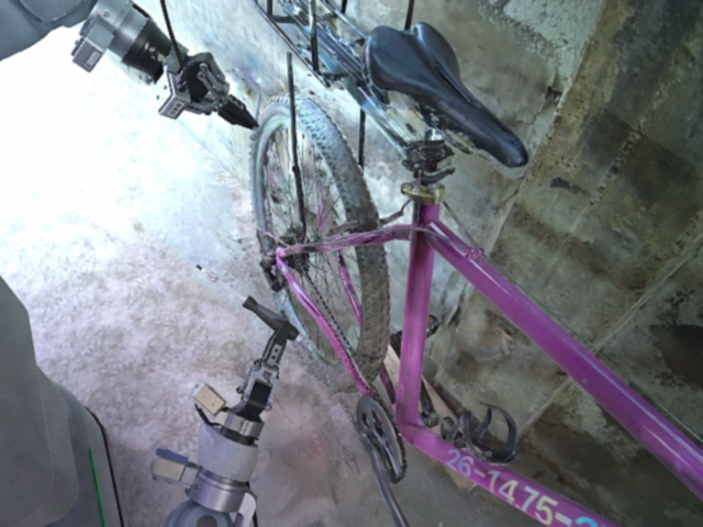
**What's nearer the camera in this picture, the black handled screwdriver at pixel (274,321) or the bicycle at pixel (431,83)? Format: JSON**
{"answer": "bicycle"}

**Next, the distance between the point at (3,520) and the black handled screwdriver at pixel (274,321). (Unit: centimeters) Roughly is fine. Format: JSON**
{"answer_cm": 36}

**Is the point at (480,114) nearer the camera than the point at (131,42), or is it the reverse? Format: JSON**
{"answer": "point at (480,114)"}

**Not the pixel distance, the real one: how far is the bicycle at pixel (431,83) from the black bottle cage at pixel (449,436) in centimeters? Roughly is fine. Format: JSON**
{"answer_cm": 46}

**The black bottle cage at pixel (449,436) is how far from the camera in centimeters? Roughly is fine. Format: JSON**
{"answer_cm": 73}

